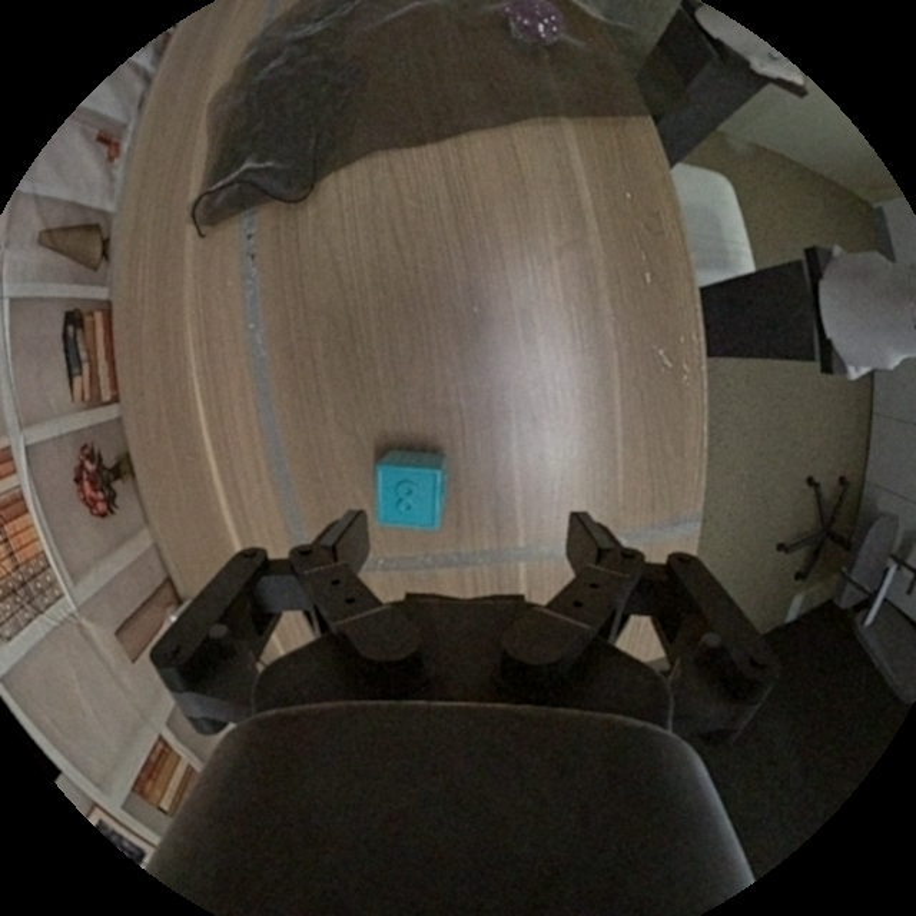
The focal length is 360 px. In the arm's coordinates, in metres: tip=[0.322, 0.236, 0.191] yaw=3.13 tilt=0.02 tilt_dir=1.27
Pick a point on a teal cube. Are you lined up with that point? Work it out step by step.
Teal cube: pixel (420, 507)
Going straight down, the gripper lands at: (471, 440)
Offset right in the picture ≈ -0.042 m
Offset up in the picture ≈ -0.045 m
Picture right, in the arm's axes = (cos(yaw), sin(yaw)) = (cos(3.13), sin(3.13)) = (-1.000, 0.012)
Picture up, in the arm's axes = (-sin(yaw), cos(yaw)) = (-0.012, -1.000)
Move = offset right · picture right + offset up · picture up = -0.042 · (-1.000, 0.012) + (-0.045) · (-0.012, -1.000) = (0.043, 0.044) m
New position = tip + move = (0.322, 0.236) + (0.043, 0.044) = (0.365, 0.280) m
Length of the move = √(0.043² + 0.044²) = 0.062 m
Lined up (within 0.02 m)? 0.062 ≥ 0.02, so no
